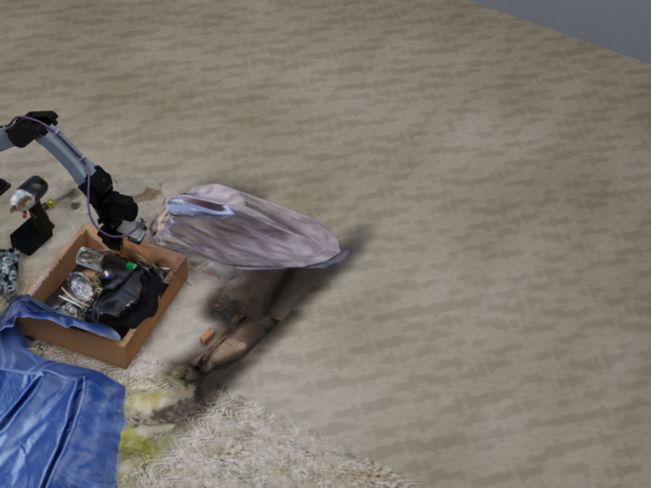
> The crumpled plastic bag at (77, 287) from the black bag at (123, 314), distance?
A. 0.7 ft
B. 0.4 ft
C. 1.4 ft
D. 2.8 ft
A
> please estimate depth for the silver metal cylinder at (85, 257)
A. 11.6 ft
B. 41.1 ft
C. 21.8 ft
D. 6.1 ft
A
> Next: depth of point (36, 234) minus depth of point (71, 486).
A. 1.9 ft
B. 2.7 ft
A
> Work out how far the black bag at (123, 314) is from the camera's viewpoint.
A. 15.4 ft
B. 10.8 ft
B
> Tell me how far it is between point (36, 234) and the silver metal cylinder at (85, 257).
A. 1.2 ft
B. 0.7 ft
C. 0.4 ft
B
